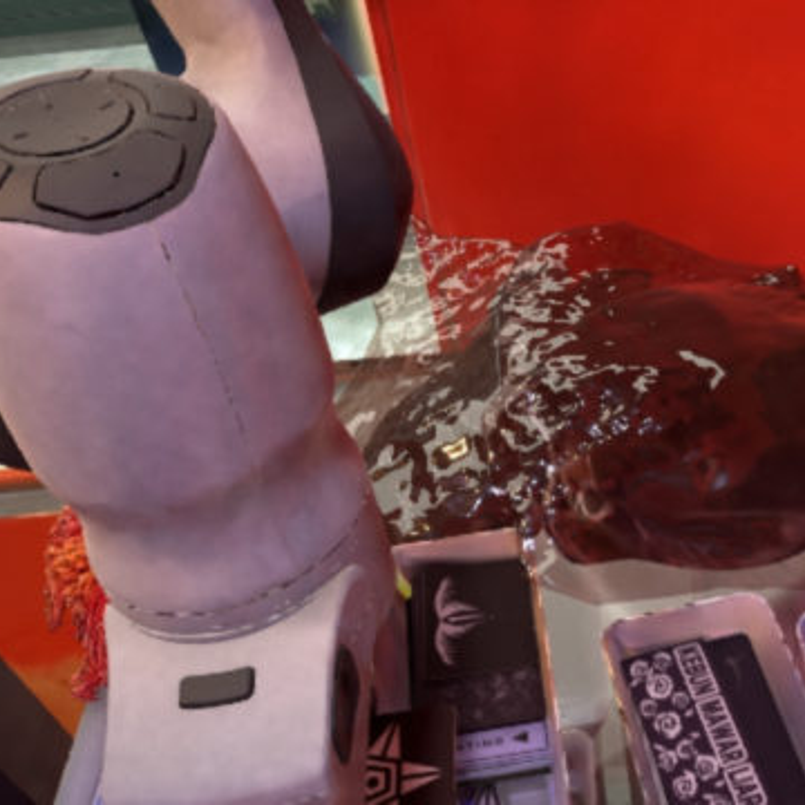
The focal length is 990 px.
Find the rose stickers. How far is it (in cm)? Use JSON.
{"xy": [714, 736], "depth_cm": 47.3}
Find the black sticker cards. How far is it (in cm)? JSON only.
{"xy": [484, 707], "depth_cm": 48.7}
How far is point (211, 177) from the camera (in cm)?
23.6
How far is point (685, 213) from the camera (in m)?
0.95
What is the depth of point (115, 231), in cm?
22.2
